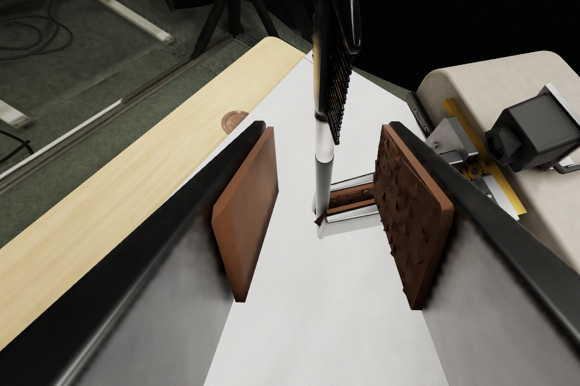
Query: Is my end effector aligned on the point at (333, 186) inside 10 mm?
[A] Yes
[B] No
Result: [B]
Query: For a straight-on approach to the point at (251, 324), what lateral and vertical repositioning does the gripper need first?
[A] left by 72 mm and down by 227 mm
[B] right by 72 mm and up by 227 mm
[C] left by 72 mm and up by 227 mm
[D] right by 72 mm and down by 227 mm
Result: [A]
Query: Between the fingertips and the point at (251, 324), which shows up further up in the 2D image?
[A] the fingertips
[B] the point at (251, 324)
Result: [A]
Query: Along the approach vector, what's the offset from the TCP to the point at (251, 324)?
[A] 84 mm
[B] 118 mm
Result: [A]
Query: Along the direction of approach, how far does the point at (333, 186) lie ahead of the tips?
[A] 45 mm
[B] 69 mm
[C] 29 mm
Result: [C]
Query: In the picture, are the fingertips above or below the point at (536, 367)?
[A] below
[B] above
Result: [B]
